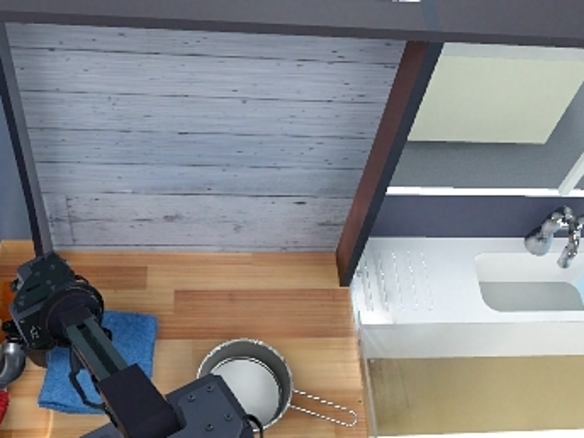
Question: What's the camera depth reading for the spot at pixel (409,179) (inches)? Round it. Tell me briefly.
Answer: Close to 67 inches.

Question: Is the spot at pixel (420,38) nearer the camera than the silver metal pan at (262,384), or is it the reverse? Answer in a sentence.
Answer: The spot at pixel (420,38) sits closer.

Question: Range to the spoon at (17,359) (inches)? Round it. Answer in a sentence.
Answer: Its depth is about 33 inches.

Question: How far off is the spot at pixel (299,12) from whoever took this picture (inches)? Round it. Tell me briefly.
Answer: Approximately 24 inches.

